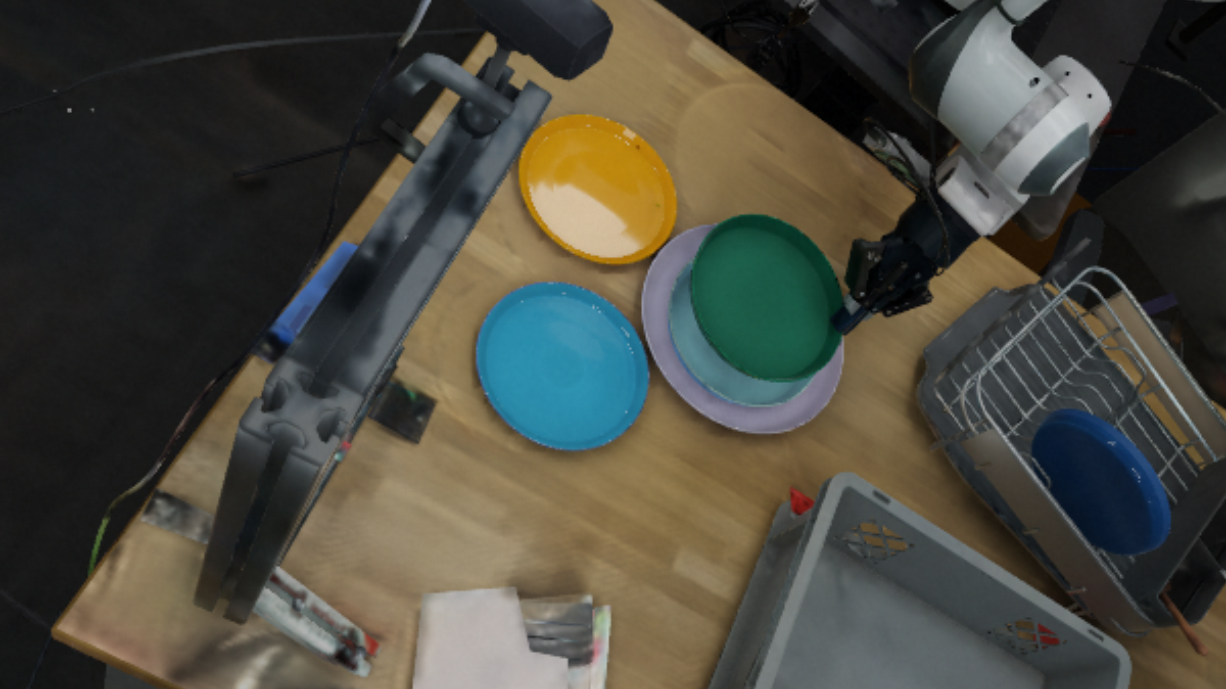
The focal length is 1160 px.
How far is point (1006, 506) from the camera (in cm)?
133.3
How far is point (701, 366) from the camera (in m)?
1.225
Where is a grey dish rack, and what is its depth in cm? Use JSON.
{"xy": [985, 393], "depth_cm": 134.8}
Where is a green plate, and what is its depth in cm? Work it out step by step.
Position in the image: (763, 319)
Edges: (767, 214), (767, 380)
Span in the image = 380 - 214 = 166 px
Actual span ≈ 17.9 cm
Distance from the camera = focal length * actual span / span in the image = 1160 * 17.9 / 166 = 125.1 cm
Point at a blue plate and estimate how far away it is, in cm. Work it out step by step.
Position in the image: (530, 360)
Edges: (498, 302), (627, 431)
Span in the image = sqrt((627 - 498)^2 + (431 - 302)^2) = 182 px
Actual span ≈ 17.7 cm
Distance from the camera = focal length * actual span / span in the image = 1160 * 17.7 / 182 = 112.8 cm
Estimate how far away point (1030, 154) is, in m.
1.038
